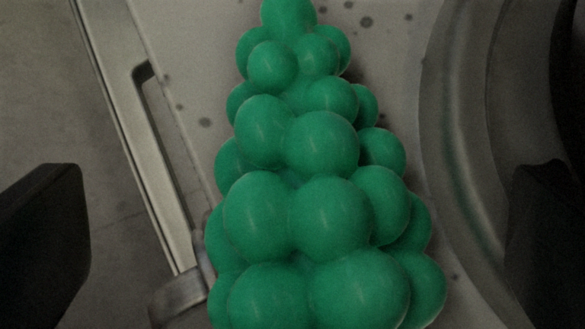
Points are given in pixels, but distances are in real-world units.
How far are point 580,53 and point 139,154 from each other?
0.194m

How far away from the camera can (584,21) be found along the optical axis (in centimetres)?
11.2

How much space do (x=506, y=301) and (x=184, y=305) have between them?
0.082 m

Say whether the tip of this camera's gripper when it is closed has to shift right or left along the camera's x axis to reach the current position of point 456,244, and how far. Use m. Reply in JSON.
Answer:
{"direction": "right", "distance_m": 0.035}

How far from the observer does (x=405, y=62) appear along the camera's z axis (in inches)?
5.05

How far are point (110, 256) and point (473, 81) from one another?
0.628 meters

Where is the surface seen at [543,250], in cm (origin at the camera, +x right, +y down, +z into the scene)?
(3.8, 1.3, 8.3)

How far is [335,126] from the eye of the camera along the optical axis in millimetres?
88

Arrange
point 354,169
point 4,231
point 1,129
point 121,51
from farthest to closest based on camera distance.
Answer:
point 1,129, point 121,51, point 354,169, point 4,231

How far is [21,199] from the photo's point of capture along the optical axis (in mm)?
77

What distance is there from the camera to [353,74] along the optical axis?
127mm

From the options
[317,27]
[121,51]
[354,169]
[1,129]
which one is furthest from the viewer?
[1,129]

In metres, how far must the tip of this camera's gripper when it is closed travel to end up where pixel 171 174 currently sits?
0.157

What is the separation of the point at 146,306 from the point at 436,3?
608 mm

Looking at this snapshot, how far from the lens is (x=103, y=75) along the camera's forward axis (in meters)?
0.262

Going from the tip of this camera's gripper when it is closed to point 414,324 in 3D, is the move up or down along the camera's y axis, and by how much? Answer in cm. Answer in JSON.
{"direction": "down", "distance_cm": 1.8}

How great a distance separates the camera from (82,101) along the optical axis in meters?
0.710

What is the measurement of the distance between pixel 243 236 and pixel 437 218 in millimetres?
55

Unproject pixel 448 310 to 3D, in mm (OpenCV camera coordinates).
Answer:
(33, 31, 117)

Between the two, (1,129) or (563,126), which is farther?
(1,129)

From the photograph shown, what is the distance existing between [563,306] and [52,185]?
0.077m

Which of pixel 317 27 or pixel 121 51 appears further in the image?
pixel 121 51

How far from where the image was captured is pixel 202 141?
4.85 inches

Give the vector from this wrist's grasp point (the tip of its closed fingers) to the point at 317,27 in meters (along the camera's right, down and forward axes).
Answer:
(0.005, -0.035, 0.005)

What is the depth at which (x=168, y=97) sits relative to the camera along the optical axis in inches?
4.93

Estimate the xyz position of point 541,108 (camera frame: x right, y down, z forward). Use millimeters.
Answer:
(55, -12, 121)

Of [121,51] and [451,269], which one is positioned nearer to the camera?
[451,269]
